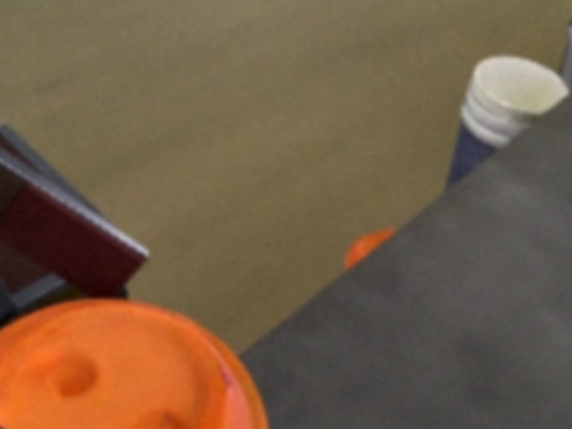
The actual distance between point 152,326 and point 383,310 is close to 259 mm.
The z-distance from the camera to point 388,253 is 563 mm.
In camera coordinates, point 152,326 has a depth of 288 mm.
